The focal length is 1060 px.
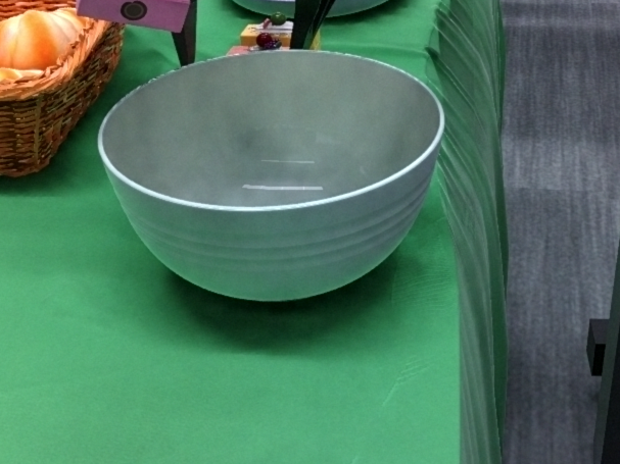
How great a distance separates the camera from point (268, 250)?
548mm

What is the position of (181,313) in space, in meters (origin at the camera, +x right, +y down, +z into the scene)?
(-0.076, 0.048, 0.625)

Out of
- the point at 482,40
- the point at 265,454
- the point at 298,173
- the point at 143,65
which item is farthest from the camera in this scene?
the point at 482,40

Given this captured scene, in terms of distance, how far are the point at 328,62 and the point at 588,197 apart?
1.44 m

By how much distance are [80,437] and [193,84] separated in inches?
9.87

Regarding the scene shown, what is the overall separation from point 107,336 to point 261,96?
0.20 metres

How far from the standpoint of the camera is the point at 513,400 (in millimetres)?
1570

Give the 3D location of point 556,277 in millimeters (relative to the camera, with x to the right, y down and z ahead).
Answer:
(417, 78, 1818)

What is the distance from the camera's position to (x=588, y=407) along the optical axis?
155.0 centimetres

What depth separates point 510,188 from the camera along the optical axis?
2.07 m

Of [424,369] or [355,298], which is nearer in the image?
[424,369]

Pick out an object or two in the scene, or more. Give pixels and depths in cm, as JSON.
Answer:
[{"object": "large bowl", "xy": [307, 209], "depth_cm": 53.1}]

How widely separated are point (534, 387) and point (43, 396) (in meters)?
1.14

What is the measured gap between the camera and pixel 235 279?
0.57 m

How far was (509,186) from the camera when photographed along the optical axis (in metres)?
2.08

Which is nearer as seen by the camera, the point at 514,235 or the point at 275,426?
the point at 275,426

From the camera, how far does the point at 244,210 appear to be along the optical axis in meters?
0.53

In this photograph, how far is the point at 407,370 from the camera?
0.57 metres
